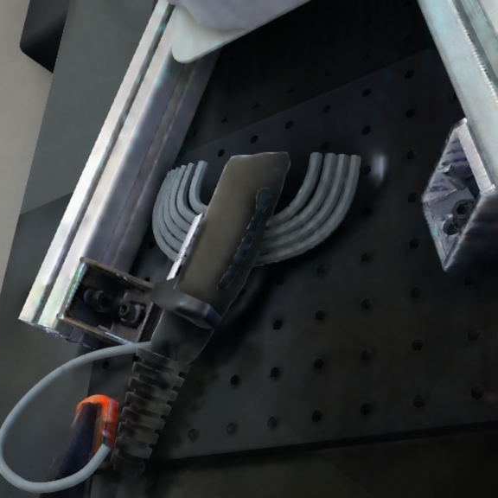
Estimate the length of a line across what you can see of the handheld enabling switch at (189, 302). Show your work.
Actual size ≈ 17.2 cm
Edges: (115, 440), (271, 152)
Apparent size = √((271 − 115)² + (440 − 152)²) = 328 px
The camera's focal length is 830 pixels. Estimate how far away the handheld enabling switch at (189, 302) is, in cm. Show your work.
Depth = focal length × actual size / apparent size = 830 × 17.2 / 328 = 43.5 cm
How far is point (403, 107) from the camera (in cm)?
43.0
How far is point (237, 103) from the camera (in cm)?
52.8
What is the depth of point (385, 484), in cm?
35.9
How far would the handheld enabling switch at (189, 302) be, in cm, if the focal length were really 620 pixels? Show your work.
Depth = focal length × actual size / apparent size = 620 × 17.2 / 328 = 32.5 cm
